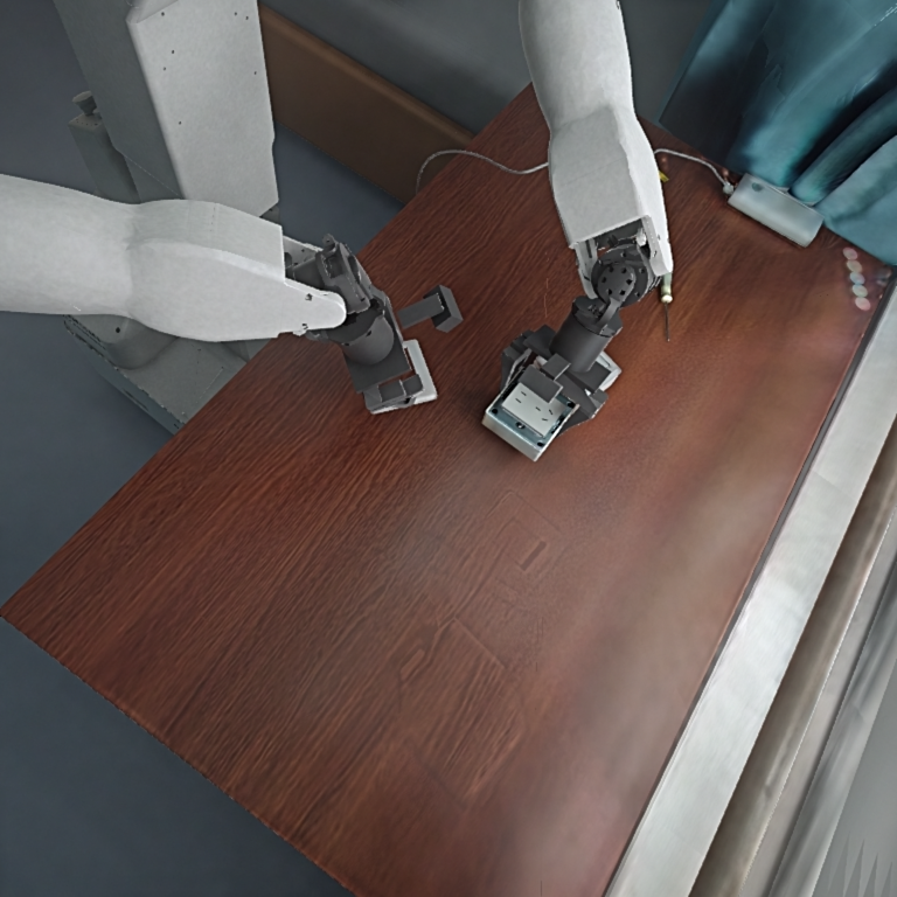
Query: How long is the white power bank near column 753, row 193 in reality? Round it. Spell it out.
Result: fifteen centimetres
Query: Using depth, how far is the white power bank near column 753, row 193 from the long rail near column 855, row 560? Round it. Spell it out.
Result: sixty-seven centimetres
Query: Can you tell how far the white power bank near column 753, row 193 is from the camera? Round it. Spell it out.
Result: one hundred nine centimetres
